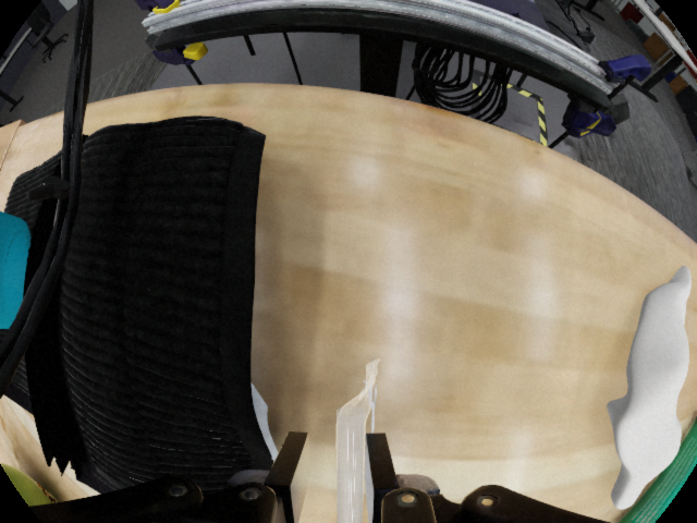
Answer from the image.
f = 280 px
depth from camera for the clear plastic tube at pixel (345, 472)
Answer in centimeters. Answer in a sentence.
The clear plastic tube at pixel (345, 472) lies at roughly 9.2 cm from the camera.
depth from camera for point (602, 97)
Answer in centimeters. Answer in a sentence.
Point (602, 97) lies at roughly 20.3 cm from the camera.
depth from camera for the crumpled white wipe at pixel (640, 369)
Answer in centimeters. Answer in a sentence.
The crumpled white wipe at pixel (640, 369) lies at roughly 8.1 cm from the camera.
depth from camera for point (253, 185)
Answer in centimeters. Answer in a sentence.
Point (253, 185) lies at roughly 8.0 cm from the camera.
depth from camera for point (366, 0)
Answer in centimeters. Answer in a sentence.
Point (366, 0) lies at roughly 18.6 cm from the camera.
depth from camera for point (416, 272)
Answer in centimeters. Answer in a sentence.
Point (416, 272) lies at roughly 11.9 cm from the camera.
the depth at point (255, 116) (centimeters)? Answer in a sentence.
Point (255, 116) appears at a camera distance of 13.2 cm.
